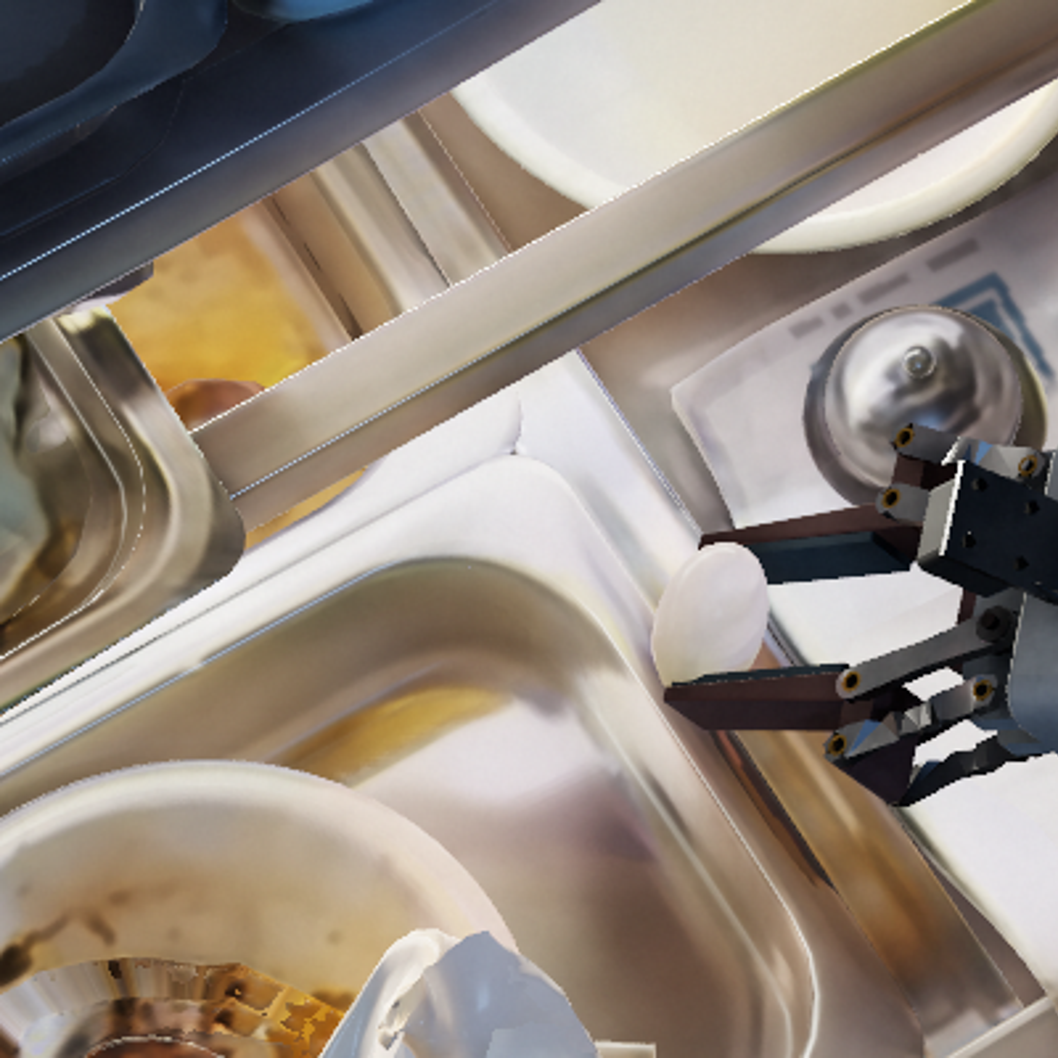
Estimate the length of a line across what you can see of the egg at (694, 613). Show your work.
Real size ≈ 3.2 cm
Endpoints: (653, 622), (769, 599)
Size in the image = sqrt((769 - 653)^2 + (622 - 599)^2) = 118 px
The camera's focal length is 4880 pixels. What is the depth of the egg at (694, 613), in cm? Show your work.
Depth = focal length * real size / size in the image = 4880 * 3.2 / 118 = 132.3 cm
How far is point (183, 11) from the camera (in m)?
1.156
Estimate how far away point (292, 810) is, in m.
1.611
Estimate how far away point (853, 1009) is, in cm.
158.6
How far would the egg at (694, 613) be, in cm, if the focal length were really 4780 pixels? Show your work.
Depth = focal length * real size / size in the image = 4780 * 3.2 / 118 = 129.6 cm
